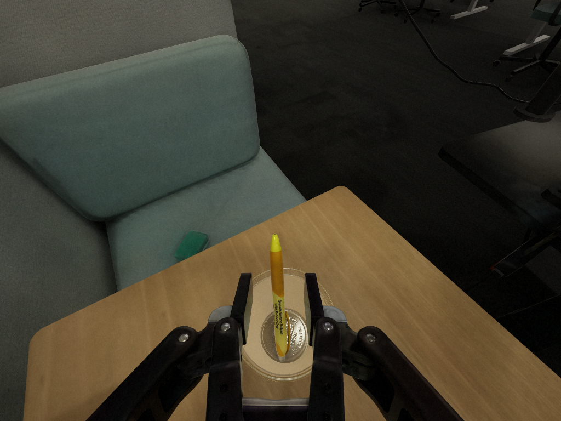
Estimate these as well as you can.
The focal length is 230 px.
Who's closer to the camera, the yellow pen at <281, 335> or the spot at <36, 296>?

yellow pen at <281, 335>

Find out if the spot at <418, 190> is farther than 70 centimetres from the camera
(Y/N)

Y

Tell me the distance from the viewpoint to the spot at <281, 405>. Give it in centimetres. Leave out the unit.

8.4

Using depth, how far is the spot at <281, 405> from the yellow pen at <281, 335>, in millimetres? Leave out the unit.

156

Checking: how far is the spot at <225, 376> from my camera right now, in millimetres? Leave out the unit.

87

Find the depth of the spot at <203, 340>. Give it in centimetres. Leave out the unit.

11.1

